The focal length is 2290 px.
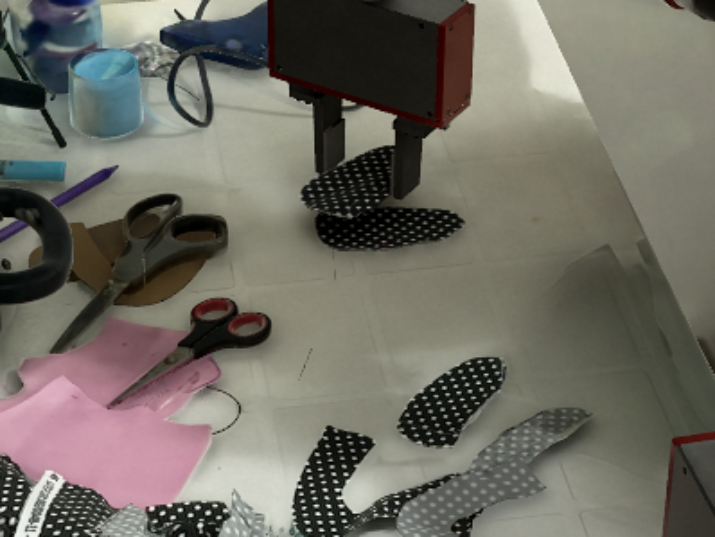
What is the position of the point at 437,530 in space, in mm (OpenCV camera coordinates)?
(49, 161, 1409)

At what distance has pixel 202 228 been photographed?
1.719m

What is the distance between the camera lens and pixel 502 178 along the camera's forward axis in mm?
1779

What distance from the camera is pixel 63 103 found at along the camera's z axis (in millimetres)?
1884

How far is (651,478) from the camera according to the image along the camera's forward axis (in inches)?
57.77

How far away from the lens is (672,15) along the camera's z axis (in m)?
2.188

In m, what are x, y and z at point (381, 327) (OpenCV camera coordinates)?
(0.017, 0.042, 1.616)

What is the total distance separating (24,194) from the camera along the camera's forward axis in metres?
1.650

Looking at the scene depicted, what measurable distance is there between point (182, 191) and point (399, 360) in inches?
10.98

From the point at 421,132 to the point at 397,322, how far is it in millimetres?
143

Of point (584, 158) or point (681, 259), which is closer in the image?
point (584, 158)

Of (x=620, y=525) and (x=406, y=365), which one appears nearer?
(x=620, y=525)

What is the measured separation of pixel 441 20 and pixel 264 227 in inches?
8.92

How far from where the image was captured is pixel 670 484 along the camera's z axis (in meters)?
1.047

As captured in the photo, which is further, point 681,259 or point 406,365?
point 681,259

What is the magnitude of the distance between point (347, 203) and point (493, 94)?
246 millimetres

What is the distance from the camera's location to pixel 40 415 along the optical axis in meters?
1.493
